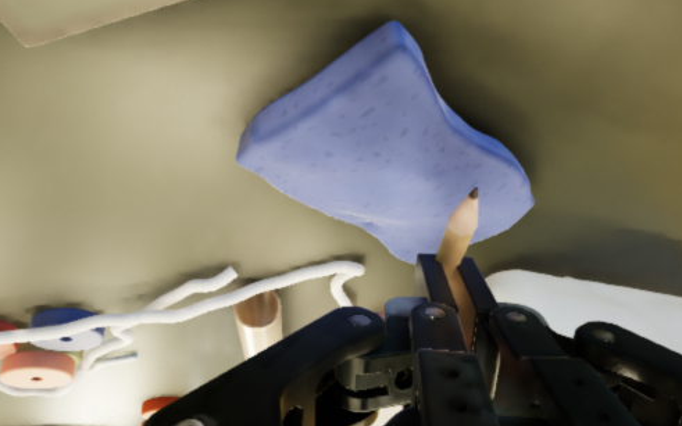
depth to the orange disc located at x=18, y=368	0.26 metres
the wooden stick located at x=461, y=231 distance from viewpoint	0.14 metres
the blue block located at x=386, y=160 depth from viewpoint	0.17 metres
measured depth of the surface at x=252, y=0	0.13 metres
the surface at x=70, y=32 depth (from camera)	0.10 metres
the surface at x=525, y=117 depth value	0.19 metres
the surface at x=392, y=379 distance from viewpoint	0.12 metres
